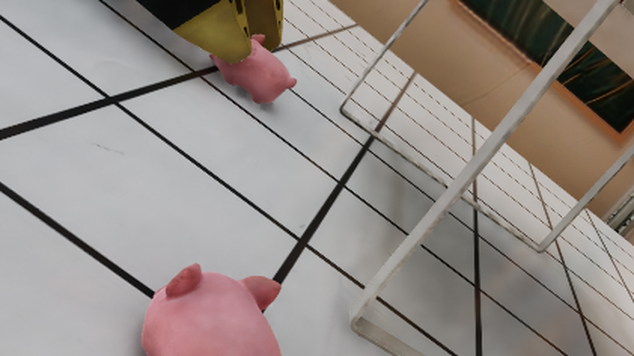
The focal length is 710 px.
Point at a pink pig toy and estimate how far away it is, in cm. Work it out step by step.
Pixel: (198, 326)
Endpoints: (143, 333), (281, 353)
Apparent span = √((281 - 143)² + (353 - 333)²) = 139 px
True span ≈ 3.7 cm
Distance from the camera = focal length × true span / apparent span = 710 × 3.7 / 139 = 18.9 cm
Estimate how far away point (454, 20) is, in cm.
102.0
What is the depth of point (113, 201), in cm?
23.9
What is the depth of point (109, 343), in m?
0.186
